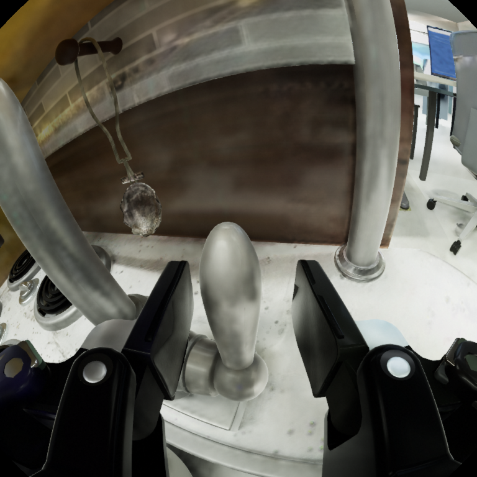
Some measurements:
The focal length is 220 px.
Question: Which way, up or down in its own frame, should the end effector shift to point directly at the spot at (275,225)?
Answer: down

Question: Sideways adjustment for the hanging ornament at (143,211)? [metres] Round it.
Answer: left by 0.07

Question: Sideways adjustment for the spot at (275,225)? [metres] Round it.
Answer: right by 0.03

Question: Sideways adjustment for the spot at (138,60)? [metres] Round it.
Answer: left by 0.07

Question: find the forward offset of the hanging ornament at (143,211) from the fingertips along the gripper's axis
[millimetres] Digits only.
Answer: 89

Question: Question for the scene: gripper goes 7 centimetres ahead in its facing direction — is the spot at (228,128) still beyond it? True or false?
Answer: True.

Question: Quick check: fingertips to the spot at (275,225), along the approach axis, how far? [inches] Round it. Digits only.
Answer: 5

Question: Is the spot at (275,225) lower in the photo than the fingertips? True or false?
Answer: False.

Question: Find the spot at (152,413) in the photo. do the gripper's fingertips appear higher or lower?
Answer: Higher.

